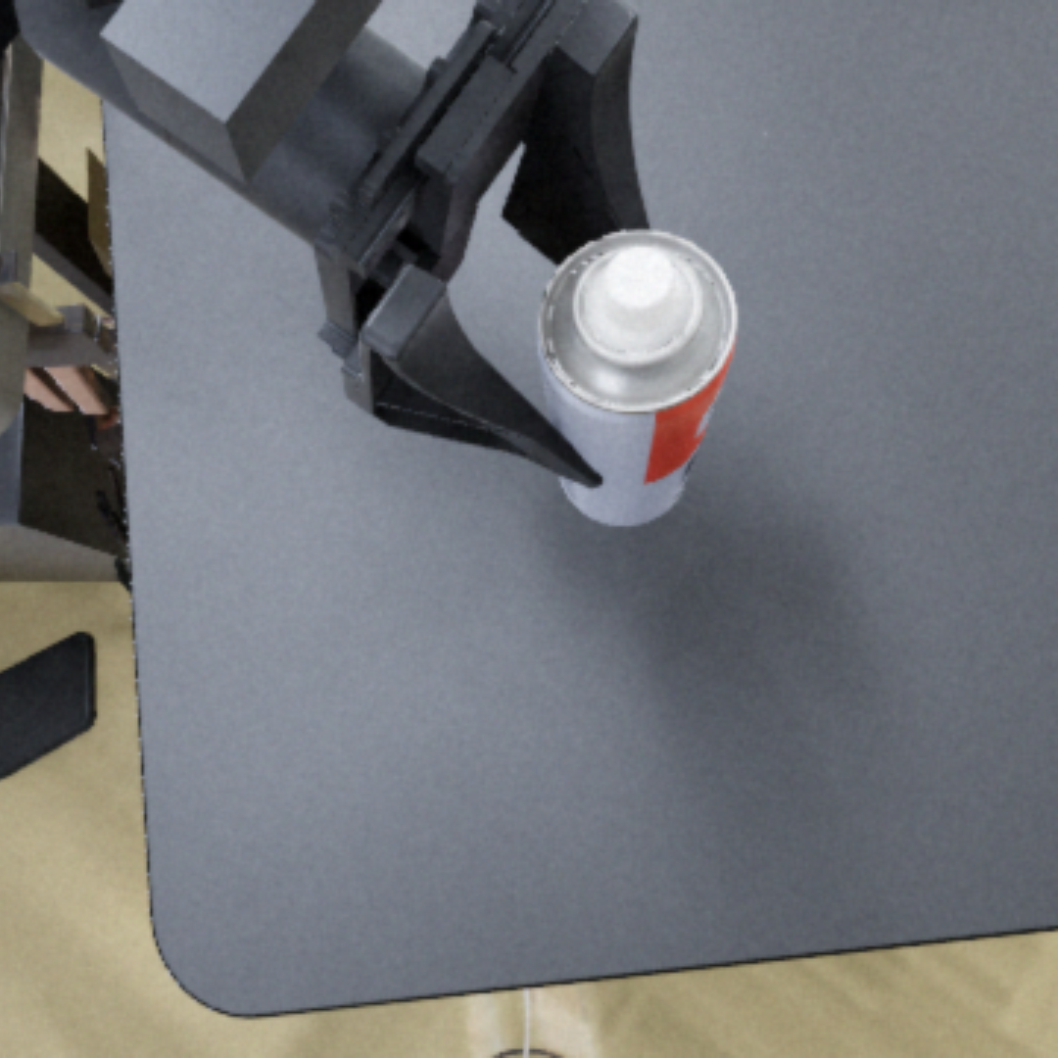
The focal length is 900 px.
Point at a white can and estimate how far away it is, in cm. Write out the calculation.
Pixel: (609, 354)
Endpoints: (544, 377), (725, 377)
Size in the image = 725 - 544 = 181 px
Real size ≈ 4.7 cm
Depth = focal length × real size / size in the image = 900 × 4.7 / 181 = 23.4 cm
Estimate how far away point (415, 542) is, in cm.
43.4
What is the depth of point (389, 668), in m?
0.423
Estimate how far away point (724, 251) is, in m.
0.438
